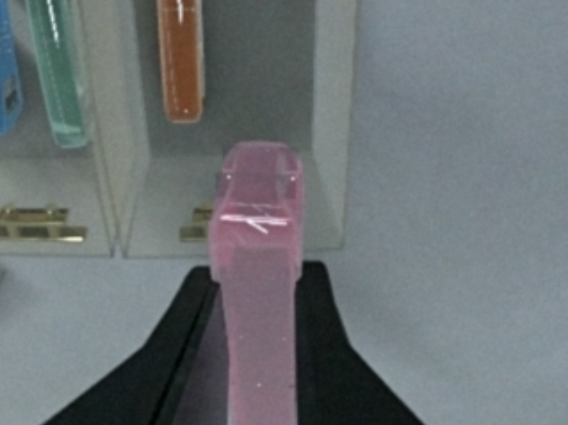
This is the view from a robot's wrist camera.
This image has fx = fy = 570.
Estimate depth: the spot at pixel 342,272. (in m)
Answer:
0.305 m, roughly.
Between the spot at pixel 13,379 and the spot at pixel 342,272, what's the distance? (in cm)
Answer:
23.4 cm
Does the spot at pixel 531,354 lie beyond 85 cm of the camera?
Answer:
no
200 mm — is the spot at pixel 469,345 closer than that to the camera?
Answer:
no
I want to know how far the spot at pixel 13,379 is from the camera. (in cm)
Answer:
About 35.0 cm from the camera.
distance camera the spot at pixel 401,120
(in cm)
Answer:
It's 25.0 cm away.
